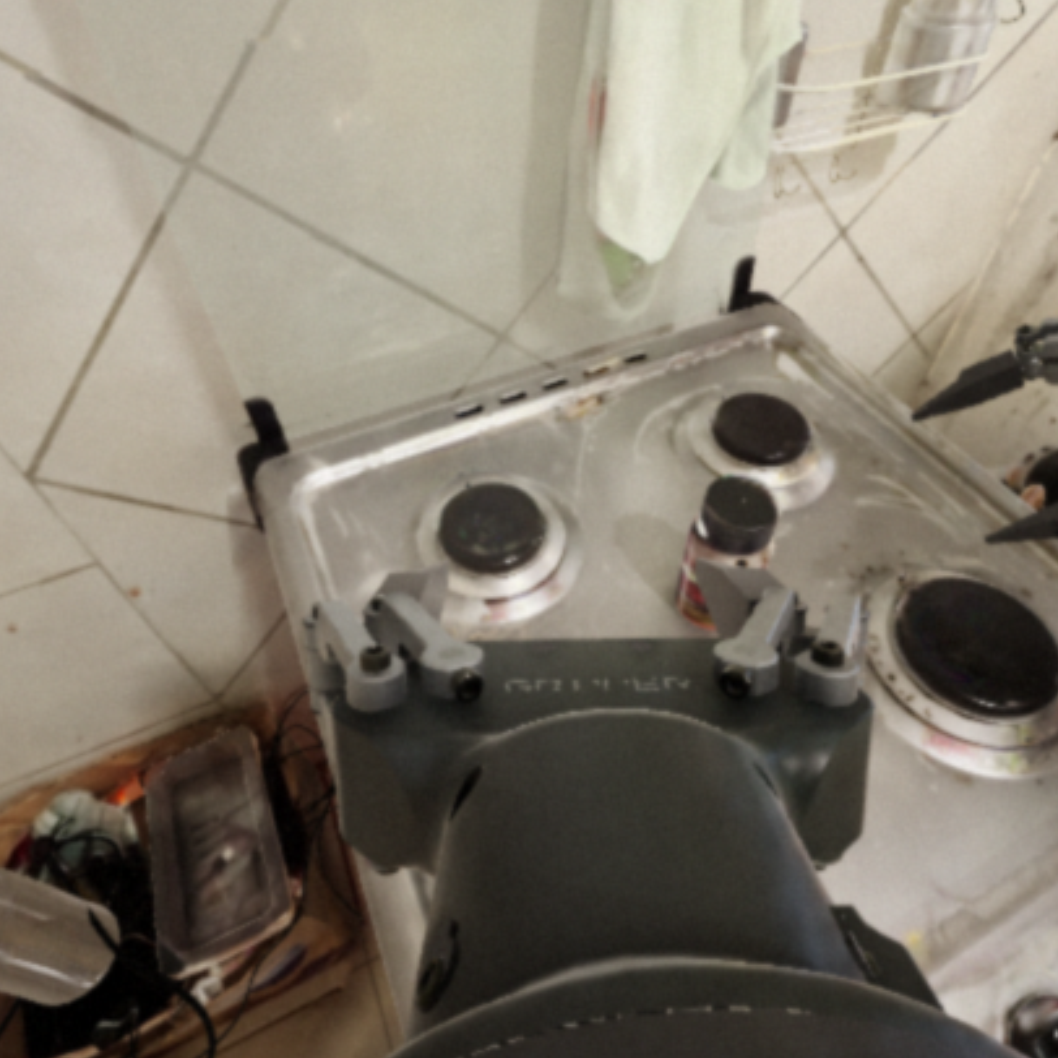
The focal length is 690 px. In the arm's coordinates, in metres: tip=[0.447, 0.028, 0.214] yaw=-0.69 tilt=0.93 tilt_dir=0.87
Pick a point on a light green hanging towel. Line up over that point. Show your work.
Light green hanging towel: pixel (710, 87)
Where the gripper would land: (560, 772)
Offset right in the picture ≈ 0.124 m
Offset up in the picture ≈ 0.430 m
Picture right, in the arm's axes = (cos(yaw), sin(yaw)) = (cos(-0.69), sin(-0.69)) = (0.771, -0.637)
Picture up, in the arm's axes = (-sin(yaw), cos(yaw)) = (0.637, 0.771)
Move = offset right · picture right + offset up · picture up = 0.124 · (0.771, -0.637) + 0.430 · (0.637, 0.771) = (0.370, 0.253) m
Goal = tip + move = (0.447, 0.028) + (0.370, 0.253) = (0.817, 0.281) m
Length of the move = √(0.370² + 0.253²) = 0.448 m
Lined up before the move (within 0.02 m)? 0.448 ≥ 0.02, so no
